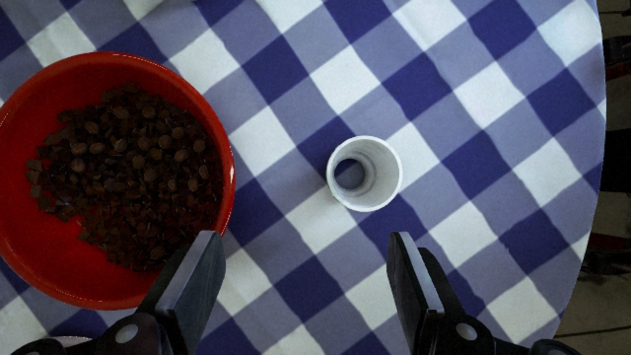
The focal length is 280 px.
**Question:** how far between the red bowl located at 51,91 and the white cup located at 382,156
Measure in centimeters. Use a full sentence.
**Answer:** The white cup located at 382,156 lies at a distance from the red bowl located at 51,91 of about 22.1 cm.

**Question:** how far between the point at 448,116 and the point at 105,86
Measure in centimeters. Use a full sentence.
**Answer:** The point at 105,86 lies at a distance from the point at 448,116 of about 26.2 cm.

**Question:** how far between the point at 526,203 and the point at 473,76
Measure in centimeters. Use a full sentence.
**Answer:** The point at 473,76 lies at a distance from the point at 526,203 of about 11.5 cm.

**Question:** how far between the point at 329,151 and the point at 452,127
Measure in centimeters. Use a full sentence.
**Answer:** The point at 452,127 lies at a distance from the point at 329,151 of about 10.3 cm.

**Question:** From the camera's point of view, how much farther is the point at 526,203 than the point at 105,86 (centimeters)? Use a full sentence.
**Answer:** Relative to the camera, the point at 526,203 is deeper than the point at 105,86 by 3.5 cm.

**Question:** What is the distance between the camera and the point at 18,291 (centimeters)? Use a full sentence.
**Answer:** The depth of the point at 18,291 is 23.3 cm.

